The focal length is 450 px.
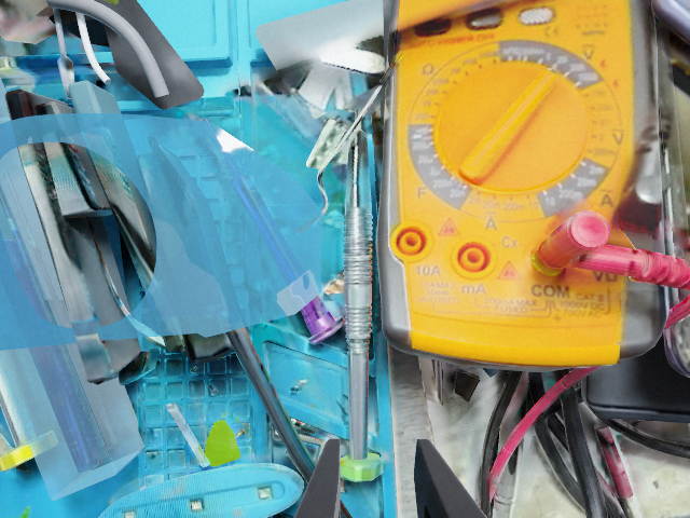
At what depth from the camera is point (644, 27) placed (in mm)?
141

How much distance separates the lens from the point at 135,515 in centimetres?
15.8

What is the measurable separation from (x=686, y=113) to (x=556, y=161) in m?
0.049

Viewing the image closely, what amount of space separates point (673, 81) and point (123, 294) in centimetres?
19.5

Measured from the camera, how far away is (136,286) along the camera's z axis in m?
0.170

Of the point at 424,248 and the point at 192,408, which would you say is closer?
the point at 424,248

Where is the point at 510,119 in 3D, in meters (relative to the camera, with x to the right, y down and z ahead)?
(0.050, -0.042, 0.135)

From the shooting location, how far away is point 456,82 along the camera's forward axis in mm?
150

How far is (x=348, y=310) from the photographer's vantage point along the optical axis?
0.160 metres

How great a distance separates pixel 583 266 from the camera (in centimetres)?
10.9

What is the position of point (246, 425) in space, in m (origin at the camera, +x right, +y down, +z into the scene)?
(-0.037, 0.063, 0.170)

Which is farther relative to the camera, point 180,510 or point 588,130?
point 180,510

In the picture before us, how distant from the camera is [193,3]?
0.178m

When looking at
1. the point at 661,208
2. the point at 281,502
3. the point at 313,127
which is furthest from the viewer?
the point at 313,127

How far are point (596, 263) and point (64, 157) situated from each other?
0.147m

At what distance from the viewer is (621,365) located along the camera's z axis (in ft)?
0.546

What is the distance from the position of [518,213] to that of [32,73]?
0.186m
